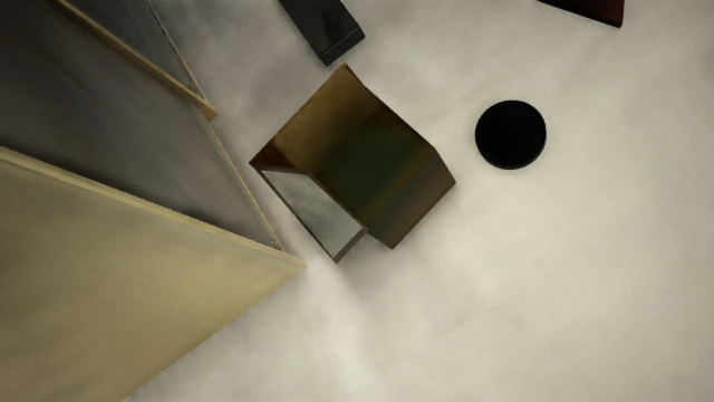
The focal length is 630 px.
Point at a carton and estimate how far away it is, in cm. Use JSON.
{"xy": [369, 178], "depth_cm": 67.6}
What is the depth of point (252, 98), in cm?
90.7
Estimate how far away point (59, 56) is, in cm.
56.0
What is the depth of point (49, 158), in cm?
43.2
